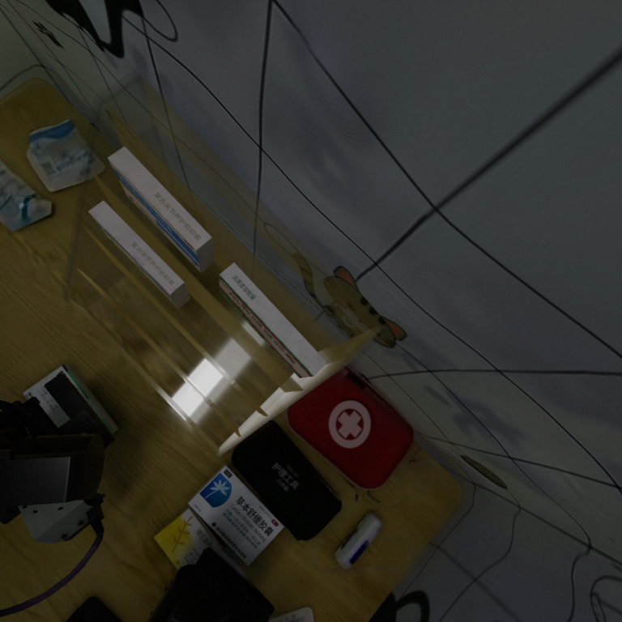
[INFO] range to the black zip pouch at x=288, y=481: 60 centimeters
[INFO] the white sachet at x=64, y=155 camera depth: 63 centimeters
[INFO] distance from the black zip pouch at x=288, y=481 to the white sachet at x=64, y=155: 62 centimeters
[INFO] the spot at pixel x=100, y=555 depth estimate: 58 centimeters
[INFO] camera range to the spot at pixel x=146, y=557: 58 centimeters
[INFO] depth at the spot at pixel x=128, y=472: 60 centimeters
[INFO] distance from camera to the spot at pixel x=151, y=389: 62 centimeters
